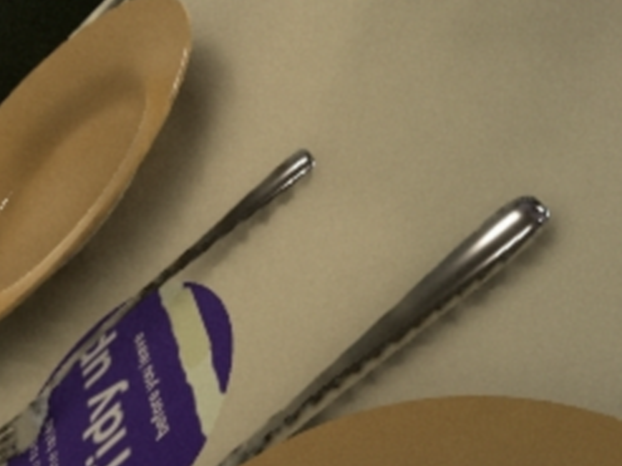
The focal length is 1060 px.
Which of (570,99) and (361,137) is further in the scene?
(361,137)

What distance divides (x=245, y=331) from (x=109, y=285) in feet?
0.349

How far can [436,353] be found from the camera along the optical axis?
0.295 metres

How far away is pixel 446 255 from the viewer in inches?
12.17

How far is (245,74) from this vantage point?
481mm

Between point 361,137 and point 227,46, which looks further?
point 227,46

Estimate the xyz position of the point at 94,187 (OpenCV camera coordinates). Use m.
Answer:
(-0.104, -0.022, 0.505)

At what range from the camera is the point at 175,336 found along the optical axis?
38.5 centimetres

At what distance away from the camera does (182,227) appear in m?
0.432

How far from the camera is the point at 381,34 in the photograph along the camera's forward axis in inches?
16.58

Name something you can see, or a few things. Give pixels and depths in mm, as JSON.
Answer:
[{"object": "silver fork", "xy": [33, 416], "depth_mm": 413}, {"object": "silver knife", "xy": [492, 248], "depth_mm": 298}]

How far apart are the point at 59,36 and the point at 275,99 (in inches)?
36.25

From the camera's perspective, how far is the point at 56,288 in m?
0.477

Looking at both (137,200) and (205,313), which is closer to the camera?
(205,313)

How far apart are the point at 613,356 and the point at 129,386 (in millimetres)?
186

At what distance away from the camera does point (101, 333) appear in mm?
402

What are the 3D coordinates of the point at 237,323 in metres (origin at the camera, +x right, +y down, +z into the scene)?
(-0.025, 0.031, 0.365)

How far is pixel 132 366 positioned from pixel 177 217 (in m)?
0.075
